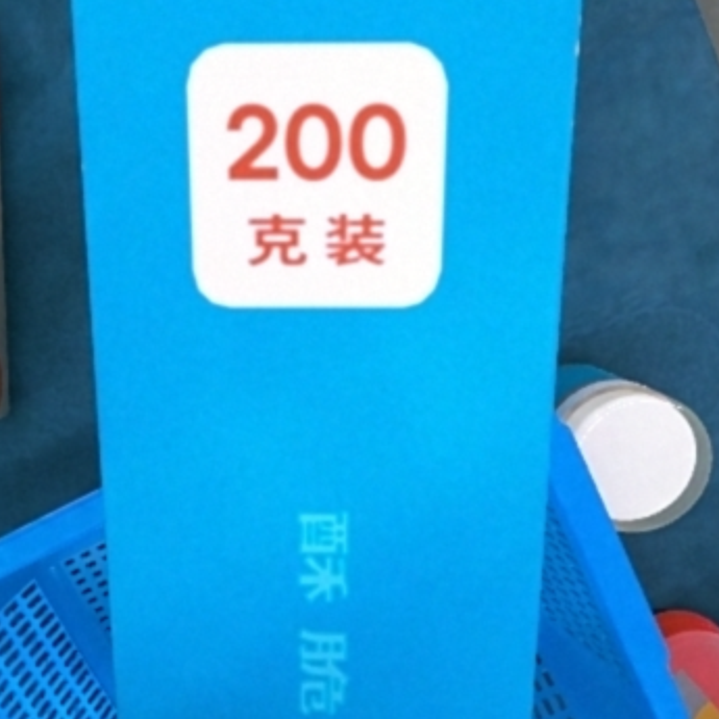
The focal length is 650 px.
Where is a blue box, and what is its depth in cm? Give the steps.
Pixel: (417, 136)
Edges: (98, 438), (552, 438)
Size in the image = 552 - 98 = 454 px
Actual size ~ 5.4 cm
Depth = focal length * actual size / size in the image = 650 * 5.4 / 454 = 7.7 cm
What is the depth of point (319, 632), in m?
0.08
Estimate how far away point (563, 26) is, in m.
0.07
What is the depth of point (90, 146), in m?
0.07
